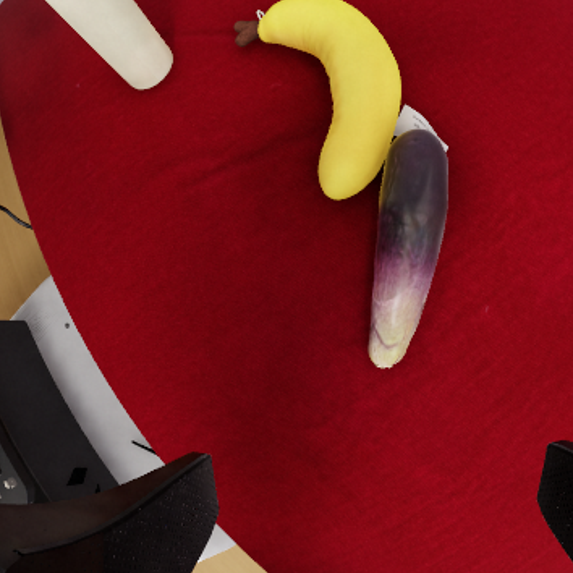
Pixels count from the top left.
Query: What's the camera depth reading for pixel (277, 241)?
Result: 28 cm.
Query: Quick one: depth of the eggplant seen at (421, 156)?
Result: 21 cm.
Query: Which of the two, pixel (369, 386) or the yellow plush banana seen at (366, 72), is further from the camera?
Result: Pixel (369, 386).
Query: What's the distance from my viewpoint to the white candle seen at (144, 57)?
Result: 27 cm.
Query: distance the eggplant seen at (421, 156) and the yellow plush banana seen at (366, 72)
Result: 7 cm.
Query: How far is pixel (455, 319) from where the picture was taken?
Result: 25 cm.
